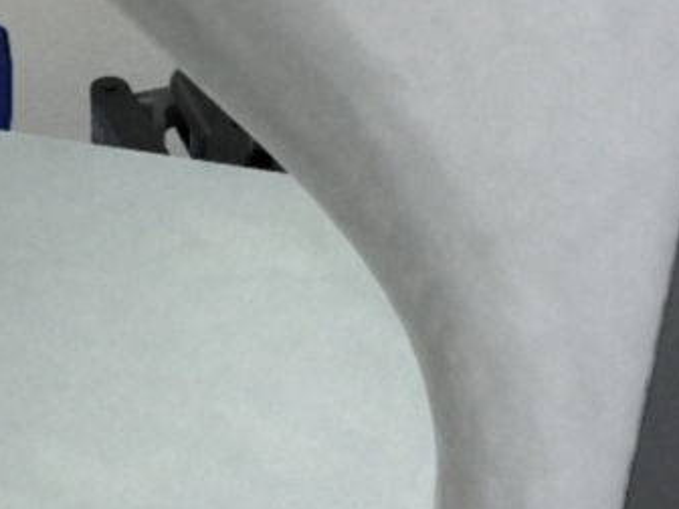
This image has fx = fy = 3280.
> distance camera the point at column 576, row 455
Answer in a sentence.
The camera is separated from the point at column 576, row 455 by 39.7 cm.
> Depth of the point at column 617, row 324 from the viewer? Answer in a sentence.
The depth of the point at column 617, row 324 is 39.7 cm.
> is the camera less than 190 cm away from the point at column 9, row 190
(yes/no)
yes
> Determine whether the point at column 73, row 150 or the point at column 469, row 63 is closer to the camera. Answer in a sentence.
Looking at the point at column 73, row 150 and the point at column 469, row 63, the camera sits closer to the point at column 469, row 63.
> From where this photo was taken, how far away is the point at column 261, row 382? Answer in a sentence.
The camera sees the point at column 261, row 382 at a depth of 80.4 cm.
> Can you tell how far the point at column 558, row 3 is from the camera? Answer in a sentence.
The range from the camera to the point at column 558, row 3 is 39.0 cm.
